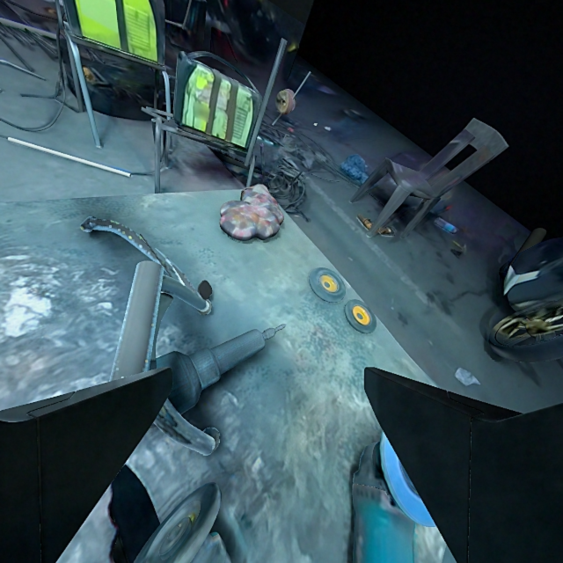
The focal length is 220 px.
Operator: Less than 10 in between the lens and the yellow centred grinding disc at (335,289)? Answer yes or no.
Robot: no
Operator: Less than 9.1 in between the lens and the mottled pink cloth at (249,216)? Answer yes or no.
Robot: no
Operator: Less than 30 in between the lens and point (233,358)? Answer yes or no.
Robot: yes
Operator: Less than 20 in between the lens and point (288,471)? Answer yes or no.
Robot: yes
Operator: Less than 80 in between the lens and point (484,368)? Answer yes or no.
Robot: yes
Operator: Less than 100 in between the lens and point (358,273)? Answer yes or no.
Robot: yes
